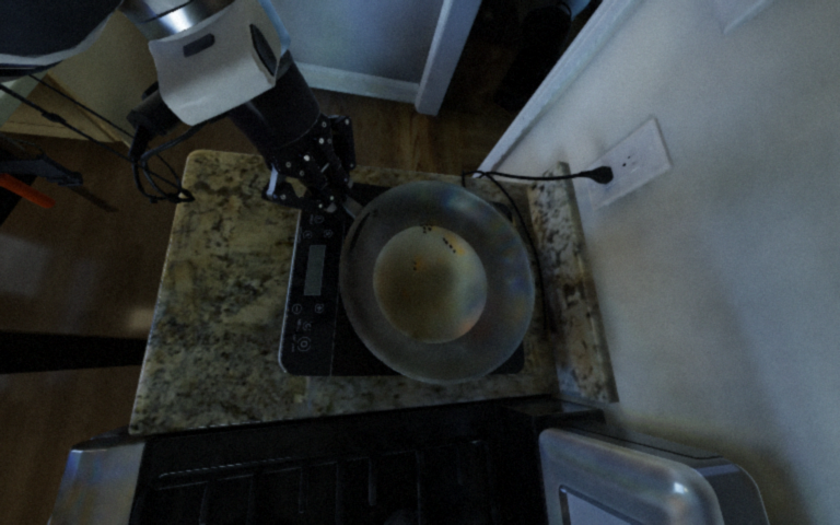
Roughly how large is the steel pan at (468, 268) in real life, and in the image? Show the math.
True size ≈ 26.7 cm
Opposite edges: (430, 180), (430, 382)
Apparent size = 382 - 180 = 202 px
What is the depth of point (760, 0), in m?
0.28
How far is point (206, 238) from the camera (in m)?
0.44
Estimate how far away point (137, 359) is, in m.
0.89
